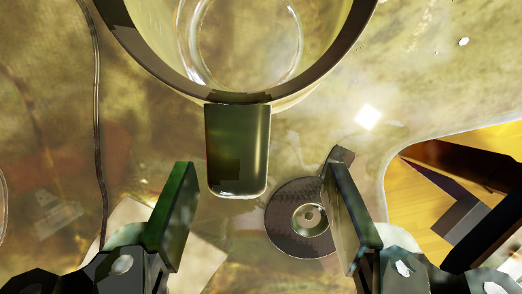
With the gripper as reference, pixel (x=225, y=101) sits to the left.
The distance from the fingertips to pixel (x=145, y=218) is twenty-five centimetres.
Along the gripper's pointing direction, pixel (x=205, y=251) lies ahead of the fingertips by eight centimetres.
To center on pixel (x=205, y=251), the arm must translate left.
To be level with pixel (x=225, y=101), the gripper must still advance two centimetres.
